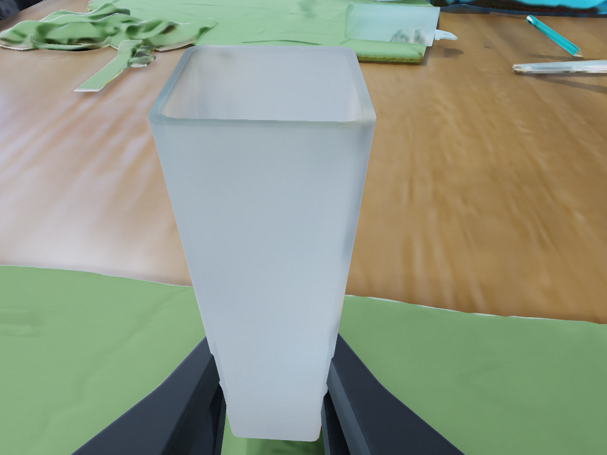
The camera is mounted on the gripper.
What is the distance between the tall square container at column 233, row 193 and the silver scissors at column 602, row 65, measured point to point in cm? 45.1
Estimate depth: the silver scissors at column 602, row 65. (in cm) 37.6
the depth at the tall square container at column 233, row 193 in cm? 5.1
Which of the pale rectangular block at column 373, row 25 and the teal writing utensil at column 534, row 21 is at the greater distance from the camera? teal writing utensil
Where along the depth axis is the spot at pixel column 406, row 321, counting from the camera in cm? 15.8
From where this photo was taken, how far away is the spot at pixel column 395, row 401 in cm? 6.6
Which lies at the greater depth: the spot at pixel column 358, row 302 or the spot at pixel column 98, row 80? spot at pixel column 98, row 80
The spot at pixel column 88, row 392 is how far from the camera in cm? 12.9
